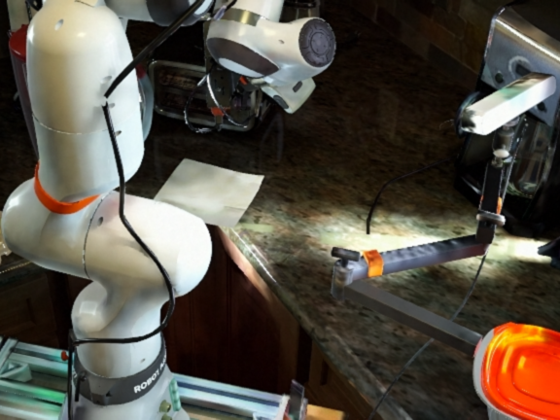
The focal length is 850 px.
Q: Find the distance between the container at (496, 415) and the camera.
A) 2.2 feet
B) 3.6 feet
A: B
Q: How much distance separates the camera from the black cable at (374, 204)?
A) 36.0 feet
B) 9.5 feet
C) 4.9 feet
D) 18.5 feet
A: C
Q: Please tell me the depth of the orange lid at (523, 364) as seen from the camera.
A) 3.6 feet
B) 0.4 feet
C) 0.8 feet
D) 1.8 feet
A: A
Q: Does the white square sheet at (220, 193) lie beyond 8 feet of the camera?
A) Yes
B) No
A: B
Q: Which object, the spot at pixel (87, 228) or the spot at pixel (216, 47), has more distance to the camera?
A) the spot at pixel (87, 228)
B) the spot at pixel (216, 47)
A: B
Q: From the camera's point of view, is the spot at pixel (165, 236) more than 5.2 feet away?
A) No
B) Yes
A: A
